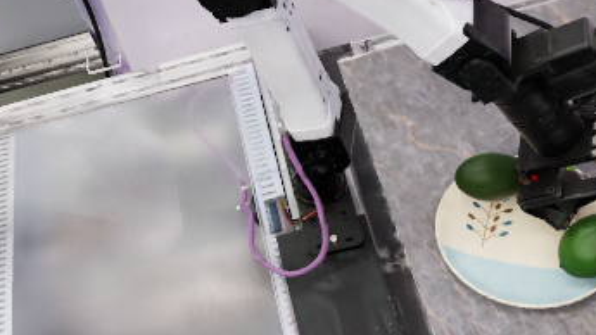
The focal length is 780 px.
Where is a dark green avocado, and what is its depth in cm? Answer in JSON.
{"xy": [477, 173], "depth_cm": 91.6}
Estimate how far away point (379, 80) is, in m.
1.115
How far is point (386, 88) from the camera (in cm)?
110.4
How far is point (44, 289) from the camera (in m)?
1.016
